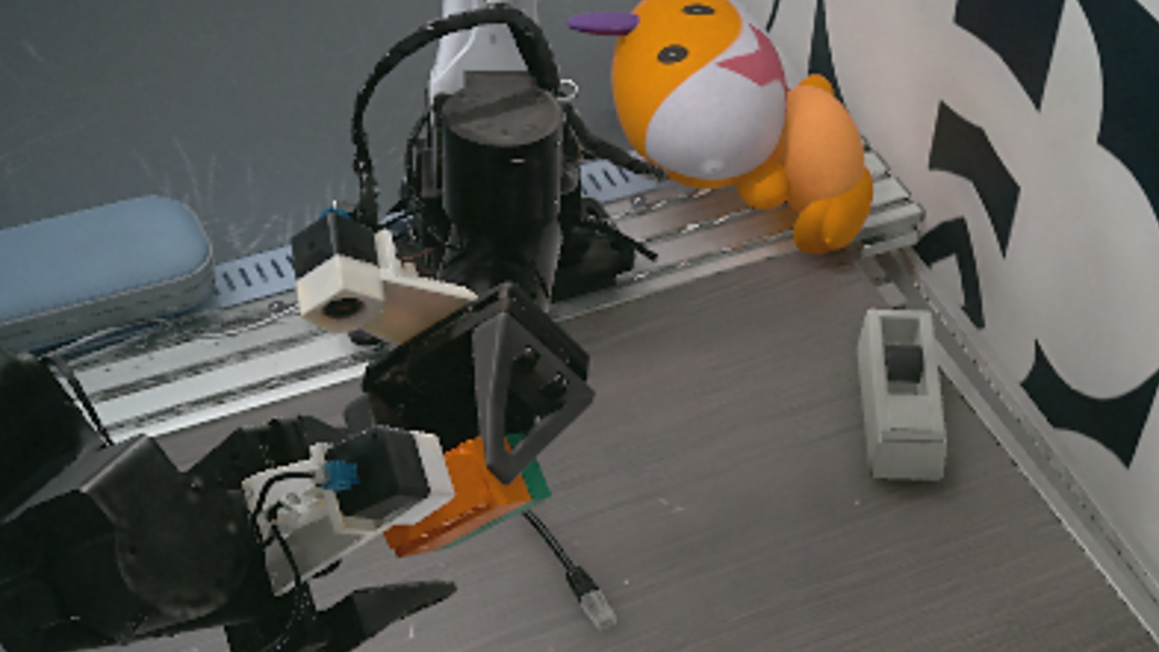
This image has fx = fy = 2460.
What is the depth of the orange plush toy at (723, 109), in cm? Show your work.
Actual size ≈ 22.7 cm
Opposite edges: (611, 12), (860, 227)
Size in pixels = √((860 − 611)² + (227 − 12)²) = 329 px
Distance = focal length × actual size / size in pixels = 2460 × 22.7 / 329 = 169.7 cm
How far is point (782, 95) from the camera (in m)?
1.679
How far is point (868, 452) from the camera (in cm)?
155.3
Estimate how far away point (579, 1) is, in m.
1.845
